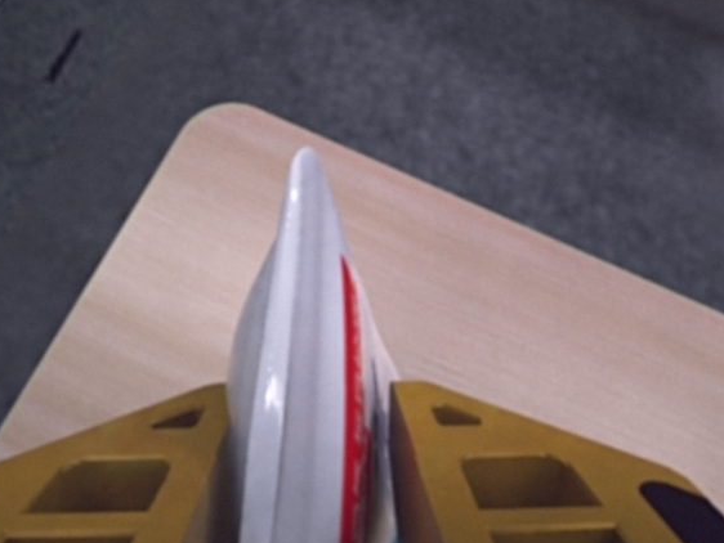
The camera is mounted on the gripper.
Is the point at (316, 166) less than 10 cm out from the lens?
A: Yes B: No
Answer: A
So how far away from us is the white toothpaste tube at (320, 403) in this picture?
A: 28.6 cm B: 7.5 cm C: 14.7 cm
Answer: B
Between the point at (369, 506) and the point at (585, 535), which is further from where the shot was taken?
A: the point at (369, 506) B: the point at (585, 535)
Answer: A
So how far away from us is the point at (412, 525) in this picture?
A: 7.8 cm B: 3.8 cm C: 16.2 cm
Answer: A
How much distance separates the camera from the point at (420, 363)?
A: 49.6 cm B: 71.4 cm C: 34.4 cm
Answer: C
